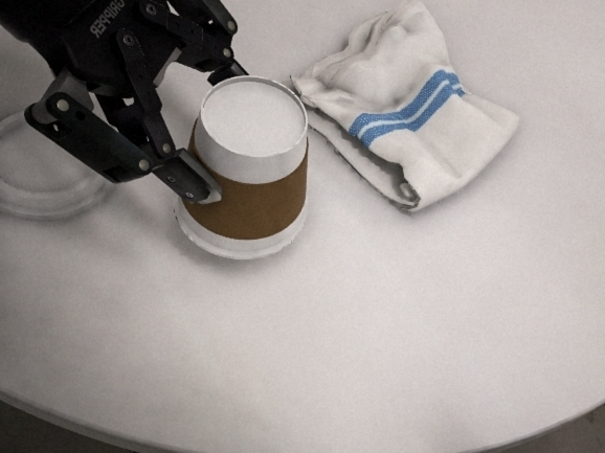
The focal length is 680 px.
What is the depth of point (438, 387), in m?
0.46
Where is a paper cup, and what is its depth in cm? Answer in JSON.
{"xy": [265, 160], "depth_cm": 37.2}
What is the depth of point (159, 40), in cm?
36.9
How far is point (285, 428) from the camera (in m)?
0.42
